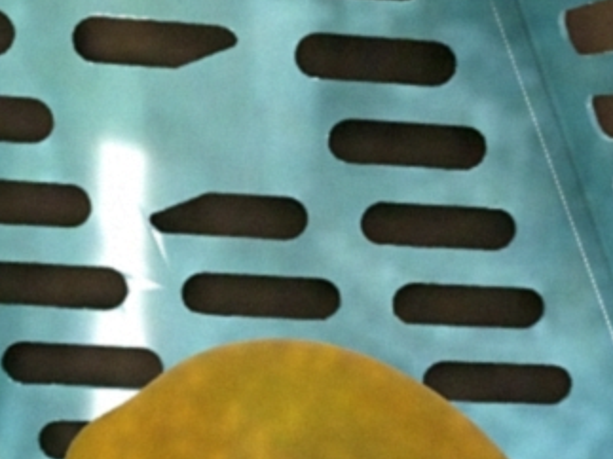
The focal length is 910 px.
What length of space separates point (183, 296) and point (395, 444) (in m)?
0.114

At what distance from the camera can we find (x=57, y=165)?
0.221m

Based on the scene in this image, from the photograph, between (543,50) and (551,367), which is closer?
(543,50)

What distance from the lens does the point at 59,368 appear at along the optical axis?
237 mm

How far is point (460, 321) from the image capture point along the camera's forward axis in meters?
0.236

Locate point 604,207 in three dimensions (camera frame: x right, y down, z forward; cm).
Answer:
(7.1, -0.5, 21.4)

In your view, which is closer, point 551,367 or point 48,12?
point 48,12

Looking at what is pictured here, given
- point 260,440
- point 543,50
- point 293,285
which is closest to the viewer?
point 260,440

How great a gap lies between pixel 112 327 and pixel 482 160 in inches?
3.97

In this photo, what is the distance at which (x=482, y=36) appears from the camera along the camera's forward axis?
21.8 centimetres

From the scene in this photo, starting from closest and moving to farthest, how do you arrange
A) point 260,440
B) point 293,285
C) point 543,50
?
point 260,440 < point 543,50 < point 293,285

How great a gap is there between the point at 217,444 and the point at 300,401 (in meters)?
0.013

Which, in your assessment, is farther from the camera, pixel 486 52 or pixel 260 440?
pixel 486 52

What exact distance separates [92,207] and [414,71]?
3.39 inches

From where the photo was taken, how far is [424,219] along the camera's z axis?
231 mm

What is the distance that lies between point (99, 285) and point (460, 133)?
3.90 inches

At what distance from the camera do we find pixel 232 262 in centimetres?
22.6

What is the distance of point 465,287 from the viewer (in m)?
0.235

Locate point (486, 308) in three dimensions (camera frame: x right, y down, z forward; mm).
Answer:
(47, 21, 236)

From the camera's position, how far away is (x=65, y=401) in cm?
23.2

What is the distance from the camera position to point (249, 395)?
13.0cm

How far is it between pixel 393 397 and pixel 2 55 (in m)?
0.134

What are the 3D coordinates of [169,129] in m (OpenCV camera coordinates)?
(-0.033, -0.024, 0.220)
